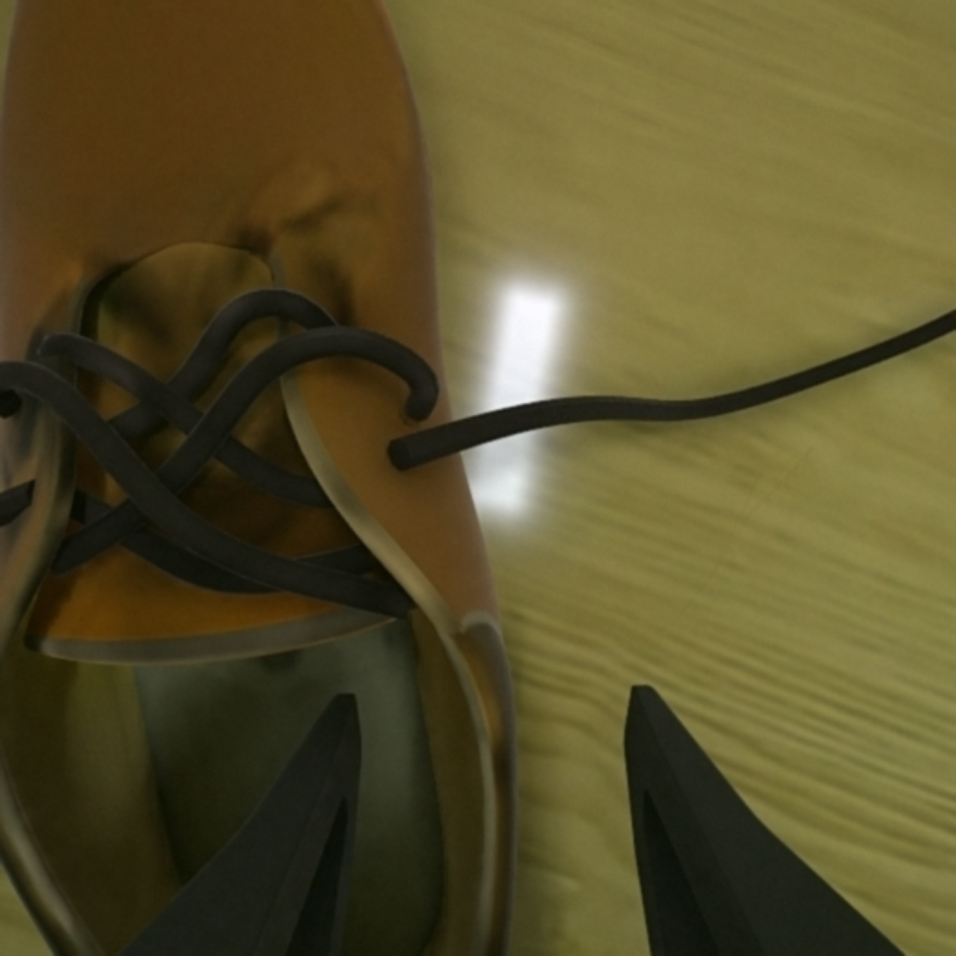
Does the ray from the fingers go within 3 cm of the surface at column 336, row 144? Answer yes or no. no
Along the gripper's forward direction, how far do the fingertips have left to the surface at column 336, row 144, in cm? ~6.9 cm
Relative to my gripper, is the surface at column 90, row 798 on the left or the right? left
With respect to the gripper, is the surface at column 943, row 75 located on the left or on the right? right
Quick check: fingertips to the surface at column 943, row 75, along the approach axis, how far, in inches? ~5.9 in
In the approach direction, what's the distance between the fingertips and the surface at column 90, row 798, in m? ~0.009 m
